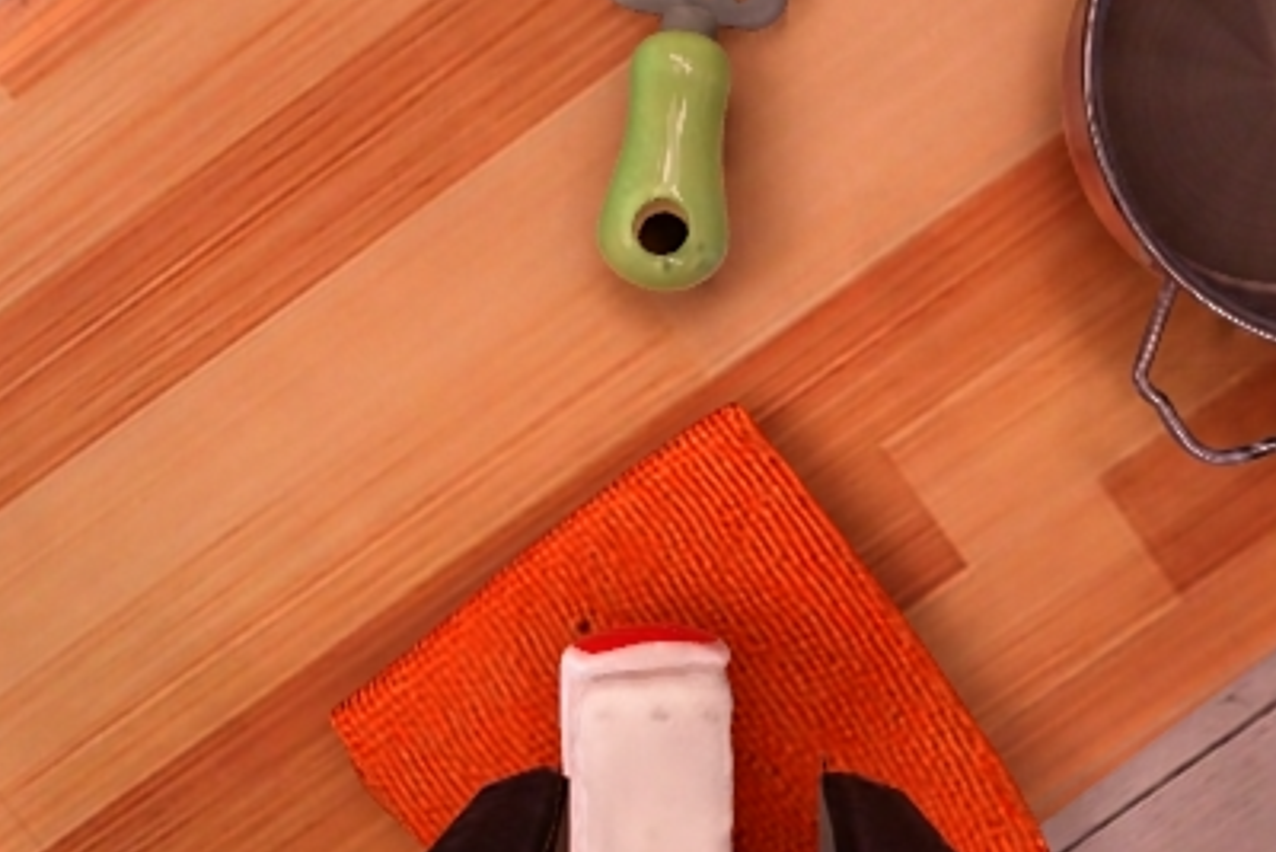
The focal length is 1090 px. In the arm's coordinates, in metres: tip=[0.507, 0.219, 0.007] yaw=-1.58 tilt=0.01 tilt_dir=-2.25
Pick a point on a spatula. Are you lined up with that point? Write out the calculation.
Spatula: pixel (687, 94)
Spot straight below the gripper: (698, 773)
Offset right in the picture ≈ -0.002 m
Offset up in the picture ≈ 0.113 m
Picture right, in the arm's axes = (cos(yaw), sin(yaw)) = (cos(-1.58), sin(-1.58)) = (-0.009, -1.000)
Picture up, in the arm's axes = (-sin(yaw), cos(yaw)) = (1.000, -0.009)
Move = offset right × picture right + offset up × picture up = -0.002 × (-0.009, -1.000) + 0.113 × (1.000, -0.009) = (0.113, 0.001) m
New position = tip + move = (0.507, 0.219) + (0.113, 0.001) = (0.620, 0.220) m
Length of the move = √(0.113² + 0.001²) = 0.113 m
Lined up (within 0.02 m)? 0.113 ≥ 0.02, so no
